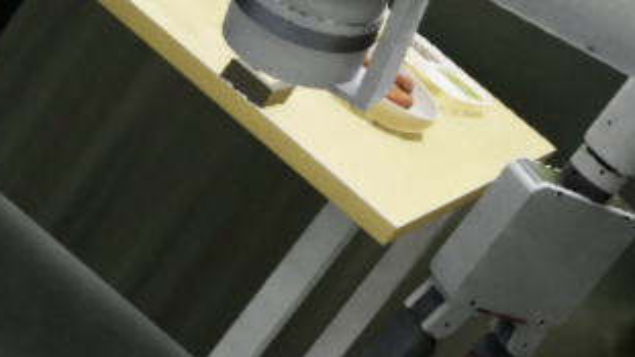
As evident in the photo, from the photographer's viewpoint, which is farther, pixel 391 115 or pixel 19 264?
pixel 19 264

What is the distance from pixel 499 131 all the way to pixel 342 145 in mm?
549

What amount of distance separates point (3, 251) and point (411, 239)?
0.756m

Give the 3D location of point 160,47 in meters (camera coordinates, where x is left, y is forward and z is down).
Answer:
(0.161, 1.806, -0.134)

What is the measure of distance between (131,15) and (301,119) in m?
0.206

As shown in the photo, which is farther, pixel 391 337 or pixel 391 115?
pixel 391 115

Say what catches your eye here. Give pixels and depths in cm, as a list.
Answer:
- white divided tray [452,100]: 225.2 cm

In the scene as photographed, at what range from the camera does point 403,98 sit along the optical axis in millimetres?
2076

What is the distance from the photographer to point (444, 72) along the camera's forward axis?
2362 mm

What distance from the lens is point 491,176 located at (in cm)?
213.3

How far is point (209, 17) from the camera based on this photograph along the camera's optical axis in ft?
6.351

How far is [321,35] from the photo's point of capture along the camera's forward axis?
1.179m

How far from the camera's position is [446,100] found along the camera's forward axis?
2250 millimetres

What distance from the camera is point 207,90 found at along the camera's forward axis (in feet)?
5.886

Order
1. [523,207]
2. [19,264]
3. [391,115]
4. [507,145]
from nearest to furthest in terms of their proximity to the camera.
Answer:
1. [523,207]
2. [391,115]
3. [507,145]
4. [19,264]

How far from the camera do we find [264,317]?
1.928 metres

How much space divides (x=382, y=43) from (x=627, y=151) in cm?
31.6

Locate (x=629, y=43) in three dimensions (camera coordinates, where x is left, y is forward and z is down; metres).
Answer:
(-0.194, 1.083, -0.084)
